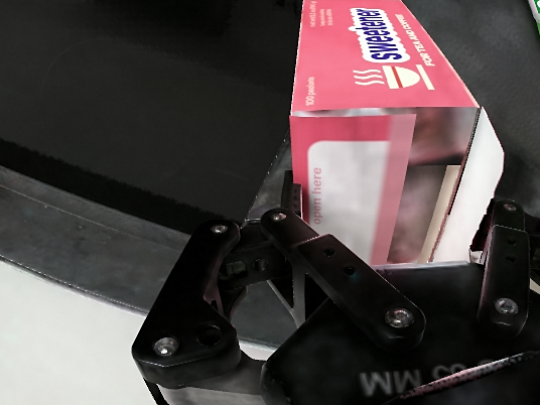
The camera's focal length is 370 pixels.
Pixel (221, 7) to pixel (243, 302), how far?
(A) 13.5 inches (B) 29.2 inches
(A) 13.5 inches
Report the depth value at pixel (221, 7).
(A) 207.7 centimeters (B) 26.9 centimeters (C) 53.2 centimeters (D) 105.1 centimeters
(B) 26.9 centimeters
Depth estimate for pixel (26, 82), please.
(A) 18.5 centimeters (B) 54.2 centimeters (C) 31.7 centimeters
(C) 31.7 centimeters
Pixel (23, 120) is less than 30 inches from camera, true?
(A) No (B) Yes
(B) Yes
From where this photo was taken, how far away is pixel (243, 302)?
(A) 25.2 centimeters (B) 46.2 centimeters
(B) 46.2 centimeters
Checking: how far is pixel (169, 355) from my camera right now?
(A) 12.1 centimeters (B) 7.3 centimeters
(B) 7.3 centimeters
